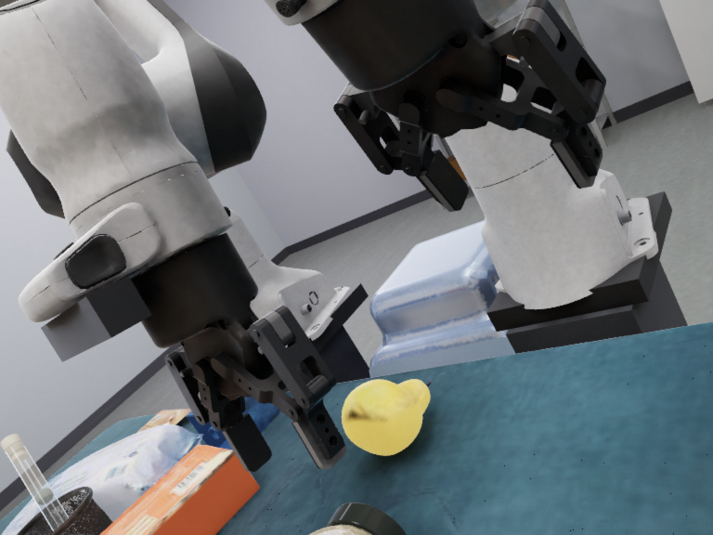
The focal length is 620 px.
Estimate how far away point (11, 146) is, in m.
0.408
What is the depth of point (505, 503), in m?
0.453
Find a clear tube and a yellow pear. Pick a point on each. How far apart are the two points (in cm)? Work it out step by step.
Clear tube: at (15, 451), depth ≈ 68.5 cm
Yellow pear: at (383, 432), depth ≈ 54.9 cm
Offset across the image ≈ 41.1 cm
Depth offset = 68.5 - 54.9 = 13.6 cm
Distance = sqrt(offset across the image^2 + depth offset^2) = sqrt(41.1^2 + 13.6^2) = 43.3 cm
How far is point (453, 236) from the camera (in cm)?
99.3
